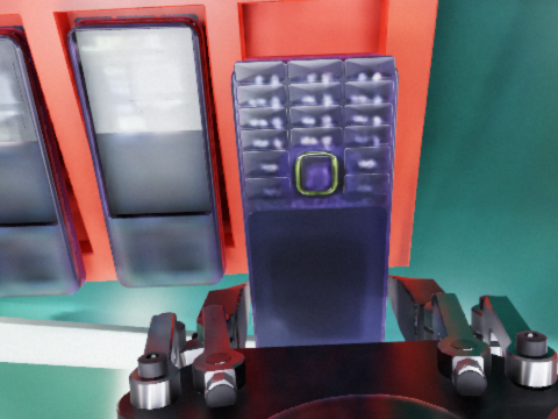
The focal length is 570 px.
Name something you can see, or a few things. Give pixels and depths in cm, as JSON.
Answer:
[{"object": "phone", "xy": [324, 197], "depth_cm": 20.0}]

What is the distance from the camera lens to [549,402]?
10.7cm

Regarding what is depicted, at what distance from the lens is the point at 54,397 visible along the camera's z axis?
1.318 ft

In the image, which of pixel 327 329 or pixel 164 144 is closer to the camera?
pixel 327 329

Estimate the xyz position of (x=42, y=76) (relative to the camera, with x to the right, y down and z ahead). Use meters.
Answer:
(-0.097, -0.055, 0.238)

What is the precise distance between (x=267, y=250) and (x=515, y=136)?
0.507ft

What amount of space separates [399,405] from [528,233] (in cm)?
26.7

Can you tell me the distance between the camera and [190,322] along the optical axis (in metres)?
0.358

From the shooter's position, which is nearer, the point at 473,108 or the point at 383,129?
the point at 383,129

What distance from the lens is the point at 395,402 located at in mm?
87

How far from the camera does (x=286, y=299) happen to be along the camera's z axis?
0.222 metres

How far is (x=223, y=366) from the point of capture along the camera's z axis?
11.7 centimetres

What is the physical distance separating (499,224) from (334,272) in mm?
146

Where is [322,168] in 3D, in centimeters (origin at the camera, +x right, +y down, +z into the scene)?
(1.5, -1.4, 19.4)

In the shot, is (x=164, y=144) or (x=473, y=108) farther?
(x=473, y=108)

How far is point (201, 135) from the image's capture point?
0.252 m

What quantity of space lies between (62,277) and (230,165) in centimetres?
10.0

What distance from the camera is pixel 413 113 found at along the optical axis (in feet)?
0.814
